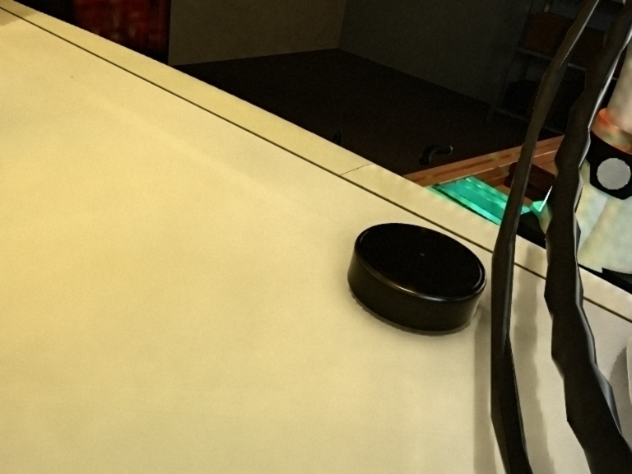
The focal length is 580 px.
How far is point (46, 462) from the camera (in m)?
0.135
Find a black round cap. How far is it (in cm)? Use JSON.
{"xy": [438, 267], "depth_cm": 20.8}
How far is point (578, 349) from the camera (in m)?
0.120
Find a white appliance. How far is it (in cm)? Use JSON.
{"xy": [440, 213], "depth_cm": 28.2}
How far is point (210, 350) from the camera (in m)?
0.176
